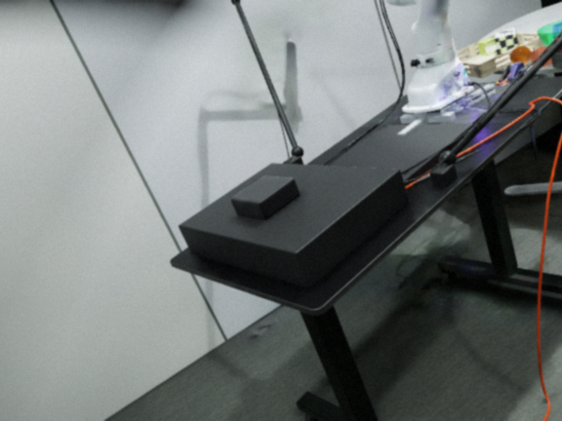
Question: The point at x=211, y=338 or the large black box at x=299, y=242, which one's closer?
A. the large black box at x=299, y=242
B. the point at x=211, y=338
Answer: A. the large black box at x=299, y=242

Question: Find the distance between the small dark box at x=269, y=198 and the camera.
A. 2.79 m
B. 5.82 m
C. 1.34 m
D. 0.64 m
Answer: C. 1.34 m

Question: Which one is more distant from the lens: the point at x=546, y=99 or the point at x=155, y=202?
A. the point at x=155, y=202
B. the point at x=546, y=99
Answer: A. the point at x=155, y=202

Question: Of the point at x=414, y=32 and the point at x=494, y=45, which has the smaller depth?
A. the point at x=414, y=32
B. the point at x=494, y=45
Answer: A. the point at x=414, y=32

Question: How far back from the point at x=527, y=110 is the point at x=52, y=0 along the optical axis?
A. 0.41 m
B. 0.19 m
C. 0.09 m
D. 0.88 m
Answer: A. 0.41 m

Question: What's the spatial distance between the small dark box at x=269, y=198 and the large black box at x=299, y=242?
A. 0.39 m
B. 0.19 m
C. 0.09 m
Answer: B. 0.19 m

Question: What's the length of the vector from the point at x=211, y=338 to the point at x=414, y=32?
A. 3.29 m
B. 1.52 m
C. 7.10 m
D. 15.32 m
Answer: B. 1.52 m

